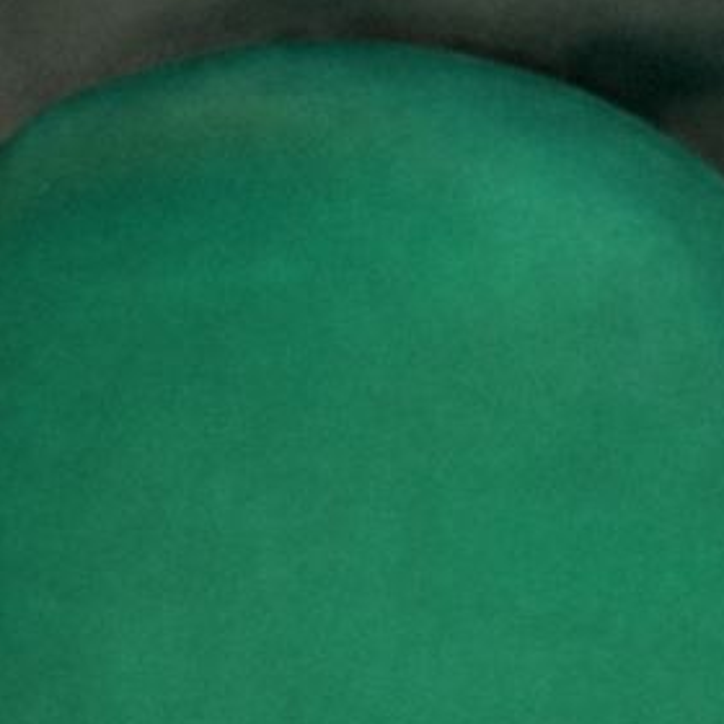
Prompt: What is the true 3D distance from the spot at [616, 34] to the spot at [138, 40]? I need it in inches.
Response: approx 1 inch

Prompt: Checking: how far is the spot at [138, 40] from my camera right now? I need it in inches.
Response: It's roughly 5 inches from the lens.

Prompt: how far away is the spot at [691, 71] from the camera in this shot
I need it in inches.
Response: Close to 5 inches.

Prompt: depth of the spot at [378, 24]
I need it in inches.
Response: Approximately 5 inches.

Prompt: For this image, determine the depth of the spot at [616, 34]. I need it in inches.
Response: 5 inches or so.

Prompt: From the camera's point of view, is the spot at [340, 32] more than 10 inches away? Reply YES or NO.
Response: NO

